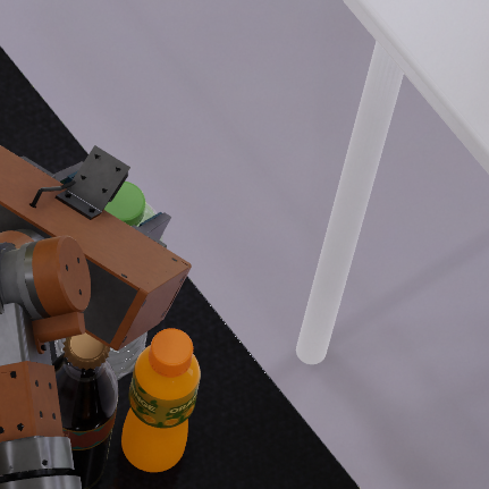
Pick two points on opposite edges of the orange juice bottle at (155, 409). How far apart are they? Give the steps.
True size ≈ 4.1 cm
Endpoints: (129, 404), (189, 416)
Size in pixels = sqrt((189 - 129)^2 + (416 - 404)^2) = 61 px
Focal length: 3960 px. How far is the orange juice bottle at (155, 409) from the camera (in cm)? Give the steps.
Depth = focal length * true size / size in pixels = 3960 * 4.1 / 61 = 266.2 cm
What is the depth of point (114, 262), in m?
2.442
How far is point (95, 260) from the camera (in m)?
2.431
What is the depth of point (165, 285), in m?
2.456
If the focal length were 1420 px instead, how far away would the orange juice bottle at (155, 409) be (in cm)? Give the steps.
Depth = focal length * true size / size in pixels = 1420 * 4.1 / 61 = 95.4 cm
